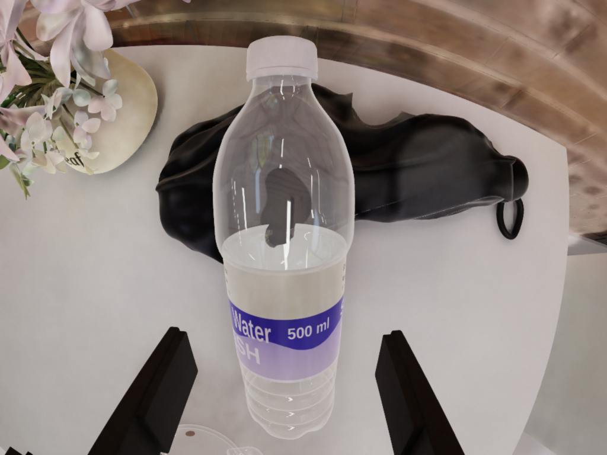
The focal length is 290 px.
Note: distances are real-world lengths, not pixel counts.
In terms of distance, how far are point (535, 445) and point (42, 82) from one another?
6.345ft

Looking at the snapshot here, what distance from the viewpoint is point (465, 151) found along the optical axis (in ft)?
0.532

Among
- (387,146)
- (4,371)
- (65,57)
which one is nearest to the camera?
(65,57)

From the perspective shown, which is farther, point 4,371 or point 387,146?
point 4,371

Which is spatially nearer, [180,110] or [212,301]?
[212,301]

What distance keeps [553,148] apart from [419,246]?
21.6 centimetres

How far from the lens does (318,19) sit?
228 millimetres

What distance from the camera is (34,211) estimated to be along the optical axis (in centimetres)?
22.5

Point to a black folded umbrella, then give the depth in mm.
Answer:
(443,162), 163 mm

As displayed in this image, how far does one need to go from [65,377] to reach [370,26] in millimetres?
459

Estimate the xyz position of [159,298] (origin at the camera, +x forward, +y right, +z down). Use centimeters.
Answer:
(21.6, -11.8, 5.9)

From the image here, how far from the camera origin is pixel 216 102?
0.780ft

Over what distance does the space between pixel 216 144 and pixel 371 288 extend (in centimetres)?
15.2

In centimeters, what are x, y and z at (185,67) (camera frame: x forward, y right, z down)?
(24.3, -11.6, -15.8)

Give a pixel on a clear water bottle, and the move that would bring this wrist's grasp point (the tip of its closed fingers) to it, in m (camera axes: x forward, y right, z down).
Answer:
[292,181], offset (0.000, 0.004, -0.064)

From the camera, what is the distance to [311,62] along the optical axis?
108 mm

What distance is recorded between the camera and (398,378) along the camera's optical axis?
0.252 ft

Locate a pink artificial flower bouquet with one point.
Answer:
[86,57]

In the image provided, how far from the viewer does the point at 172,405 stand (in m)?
0.077

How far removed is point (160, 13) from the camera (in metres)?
0.224
